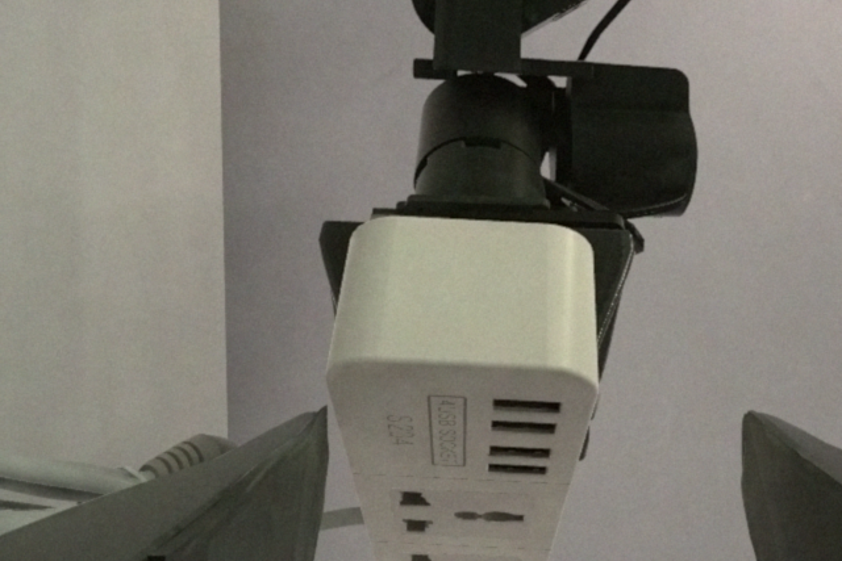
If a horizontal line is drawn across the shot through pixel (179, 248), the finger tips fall below it.
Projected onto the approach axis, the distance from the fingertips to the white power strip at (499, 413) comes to 0.8 cm.
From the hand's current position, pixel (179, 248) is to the left.
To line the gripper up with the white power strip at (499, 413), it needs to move 0.4 cm to the left.
